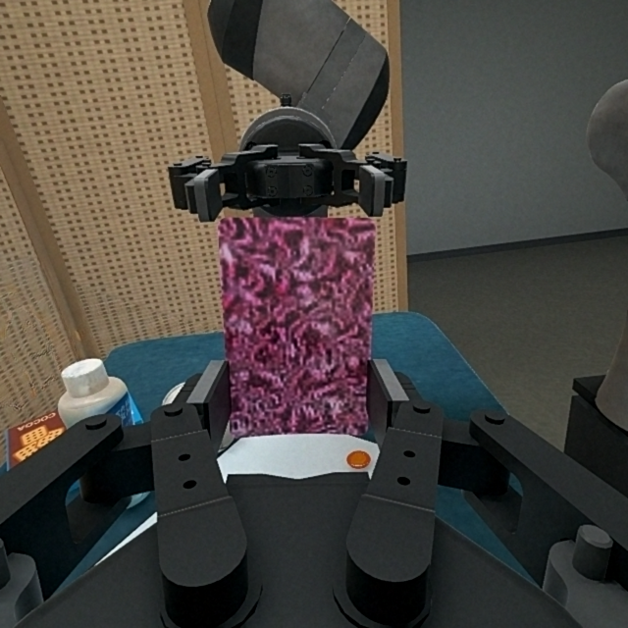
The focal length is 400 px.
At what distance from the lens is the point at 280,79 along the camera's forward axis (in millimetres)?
373

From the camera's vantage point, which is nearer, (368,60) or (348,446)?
(368,60)

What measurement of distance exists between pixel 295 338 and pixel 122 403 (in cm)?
35.2

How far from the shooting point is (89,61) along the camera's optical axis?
909 millimetres

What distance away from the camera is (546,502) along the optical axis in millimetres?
82

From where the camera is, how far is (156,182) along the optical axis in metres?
1.03

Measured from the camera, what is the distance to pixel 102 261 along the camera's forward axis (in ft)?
3.51

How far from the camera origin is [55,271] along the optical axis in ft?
3.44

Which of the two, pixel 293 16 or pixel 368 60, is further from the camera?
pixel 368 60

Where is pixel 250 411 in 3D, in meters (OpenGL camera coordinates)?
(-0.025, -0.039, -0.158)

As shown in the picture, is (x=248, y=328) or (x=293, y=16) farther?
(x=293, y=16)

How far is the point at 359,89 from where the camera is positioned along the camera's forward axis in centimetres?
36.8

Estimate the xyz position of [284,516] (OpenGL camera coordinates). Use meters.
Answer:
(-0.006, -0.038, -0.074)

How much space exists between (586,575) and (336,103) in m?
0.39

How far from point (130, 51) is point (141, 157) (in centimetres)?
22.9

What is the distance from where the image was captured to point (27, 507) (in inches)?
3.00

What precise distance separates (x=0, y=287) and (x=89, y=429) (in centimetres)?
103.6

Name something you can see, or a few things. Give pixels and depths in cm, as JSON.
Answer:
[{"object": "playing card", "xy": [273, 277], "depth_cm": 14.5}]
